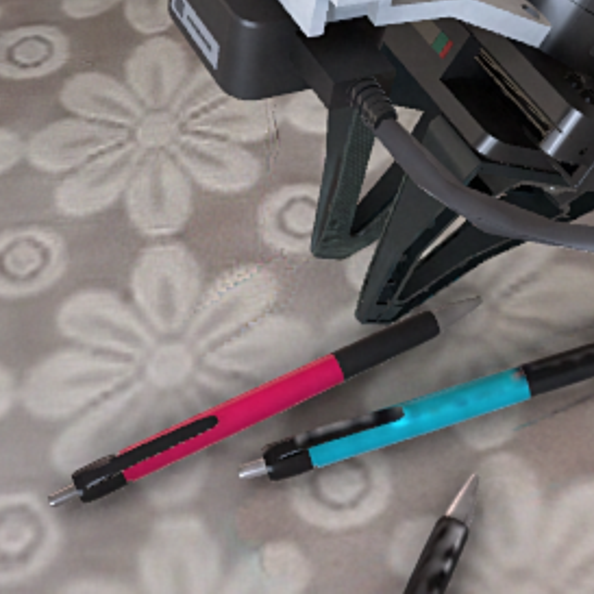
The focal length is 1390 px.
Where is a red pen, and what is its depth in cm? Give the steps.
Position in the image: (277, 390)
Endpoints: (50, 502), (338, 364)
Apparent size = sqrt((338 - 50)^2 + (502 - 364)^2) = 319 px
Physical size: about 9.4 cm
Depth = focal length * physical size / apparent size = 1390 * 9.4 / 319 = 41.0 cm
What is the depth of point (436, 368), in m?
0.44
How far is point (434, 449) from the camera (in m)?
0.42
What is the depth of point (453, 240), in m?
0.41
